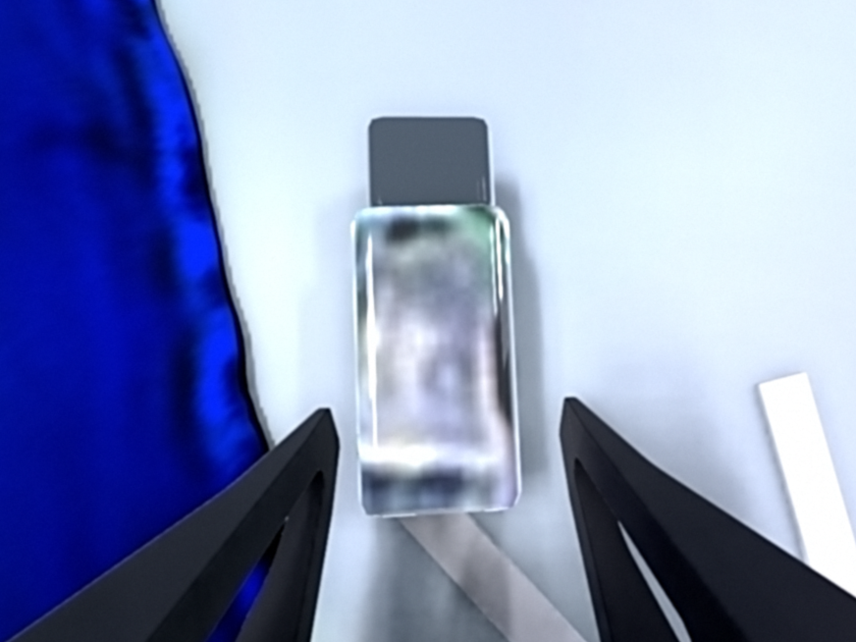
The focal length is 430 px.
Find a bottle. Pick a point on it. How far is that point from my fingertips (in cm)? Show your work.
Where the fingertips would meet: pixel (449, 420), depth ≈ 11.2 cm
Bottle: pixel (462, 335), depth ≈ 9.9 cm
Forward = object depth - fingertip depth = 9.9 - 11.2 = -1.3 cm
Right of the fingertips ≈ 0.4 cm
Down from the fingertips ≈ -2.2 cm
Distance = √(forward² + right² + down²) = √((-1.3)² + 0.4² + (-2.2)²) = 2.6 cm
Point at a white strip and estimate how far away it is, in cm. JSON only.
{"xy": [514, 603], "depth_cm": 12.9}
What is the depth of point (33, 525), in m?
0.091
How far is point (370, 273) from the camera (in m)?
0.099
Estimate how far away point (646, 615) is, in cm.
8.7
